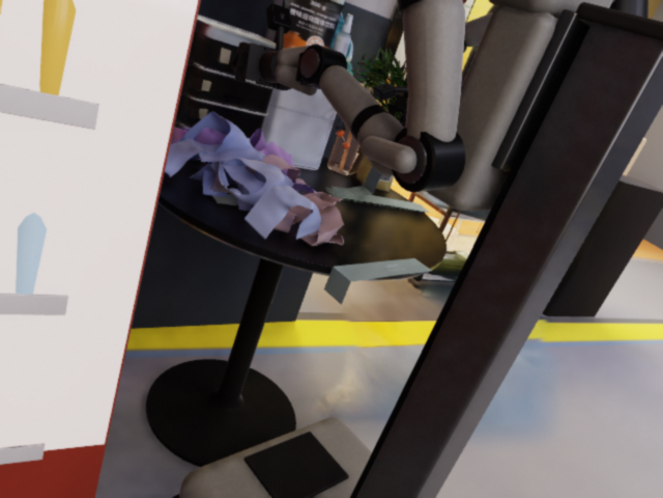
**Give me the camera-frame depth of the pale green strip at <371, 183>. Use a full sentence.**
In this image, the depth of the pale green strip at <371, 183> is roughly 1397 mm.

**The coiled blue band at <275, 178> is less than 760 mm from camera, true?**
no

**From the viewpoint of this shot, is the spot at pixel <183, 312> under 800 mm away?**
no

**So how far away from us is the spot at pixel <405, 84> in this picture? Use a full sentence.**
The spot at pixel <405, 84> has a depth from the camera of 1333 mm.

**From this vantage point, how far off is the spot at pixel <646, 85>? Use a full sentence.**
The spot at pixel <646, 85> lies at roughly 649 mm from the camera.

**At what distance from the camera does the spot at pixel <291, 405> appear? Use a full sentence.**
The spot at pixel <291, 405> is at a depth of 1693 mm.

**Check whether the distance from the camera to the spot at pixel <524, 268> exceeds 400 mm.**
yes

